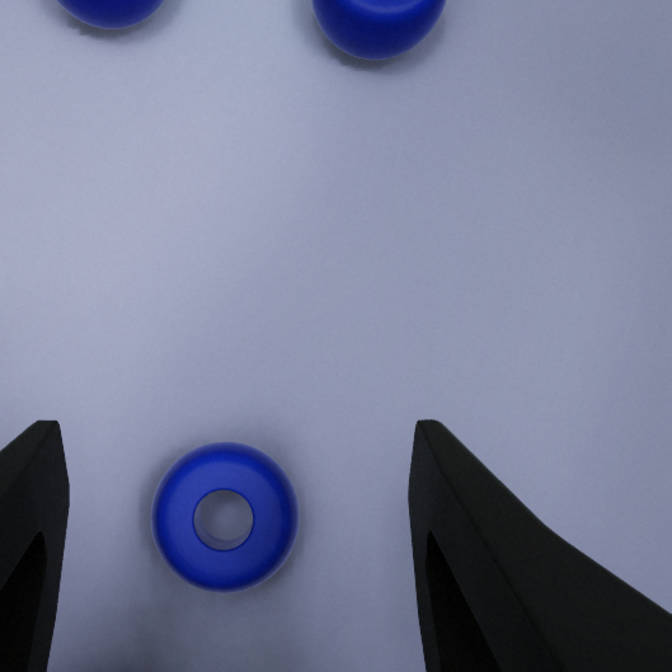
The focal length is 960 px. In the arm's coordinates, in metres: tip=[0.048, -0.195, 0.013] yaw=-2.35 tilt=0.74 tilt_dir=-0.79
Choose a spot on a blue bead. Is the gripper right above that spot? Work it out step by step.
Blue bead: pixel (186, 493)
Going straight down, the gripper lands at: (244, 453)
Gap right in the image ≈ -0.011 m
Gap up in the image ≈ -0.006 m
Image right, in the arm's axes = (cos(yaw), sin(yaw)) = (cos(-2.35), sin(-2.35)) = (-0.703, -0.711)
Image up, in the arm's axes = (-sin(yaw), cos(yaw)) = (0.711, -0.703)
Move = gap right · image right + gap up · image up = -0.011 · (-0.703, -0.711) + (-0.006) · (0.711, -0.703) = (0.003, 0.012) m
Target = tip + move = (0.048, -0.195) + (0.003, 0.012) = (0.051, -0.183) m
Distance to move = √(0.003² + 0.012²) = 0.012 m
Lined up (within 0.02 m)? 0.012 < 0.02, so yes
